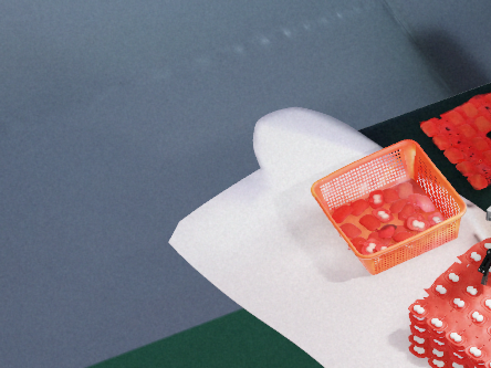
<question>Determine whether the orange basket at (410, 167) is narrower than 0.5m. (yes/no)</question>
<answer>Yes</answer>
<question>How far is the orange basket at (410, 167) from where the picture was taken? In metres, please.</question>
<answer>4.52m</answer>
